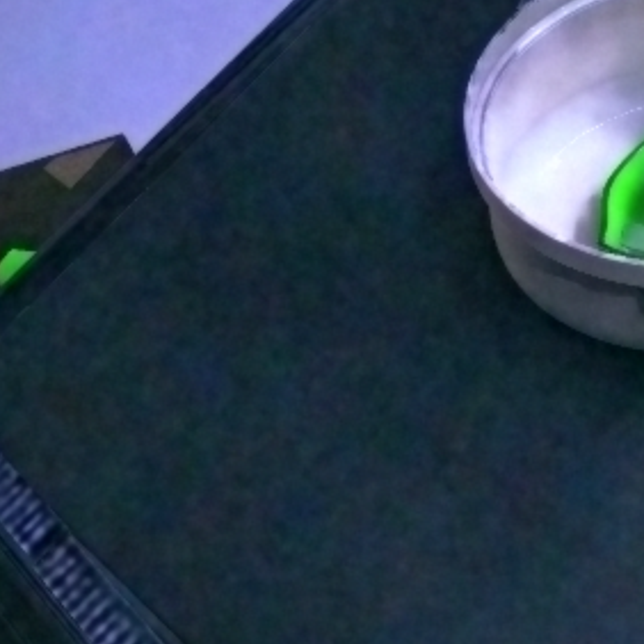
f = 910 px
* **depth margin the spot at pixel x=49, y=377 over the spot at pixel x=119, y=620 (centimeters):** 6
* **viewer distance to the spot at pixel x=332, y=21 (centimeters):** 40
* **viewer distance to the spot at pixel x=293, y=202 (centimeters):** 35
* **depth of the spot at pixel x=254, y=256 (centimeters):** 34
* **the spot at pixel x=332, y=21 to the spot at pixel x=492, y=279 dist (centimeters):** 15
* **camera depth of the spot at pixel x=492, y=279 (centimeters):** 32
* **the spot at pixel x=293, y=202 distance from the spot at pixel x=172, y=471 (centimeters):** 12
